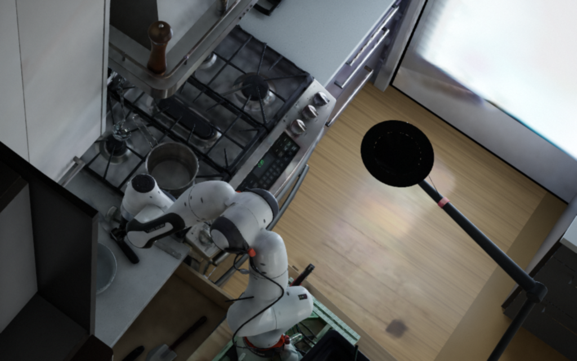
1. Is the scraper at pixel (157, 355) less than 9.6 feet from the camera? (Y/N)
N
2. In this image, which is closer: the silver saucepan at pixel (174, 176) or the spot at (415, 132)?
The spot at (415, 132), by the look of it.
3. Is the spot at (414, 42) farther from the camera than the spot at (69, 265), or is it the other way around?
My answer is the spot at (414, 42).
4. What depth would a depth sensor at the camera report for the spot at (458, 109) (feet)?
Roughly 17.7 feet.
5. Kindly provide the distance between the spot at (458, 109) and the spot at (190, 207). Answer in feet.
About 6.9 feet apart.
6. What's the camera depth reading for the spot at (204, 288) (feet)?
Around 13.9 feet.
7. The spot at (190, 207) is how far from the camera (feet)?
It's about 11.7 feet away.
8. How far away from the viewer does the spot at (290, 360) sit (feet)?
About 12.8 feet.
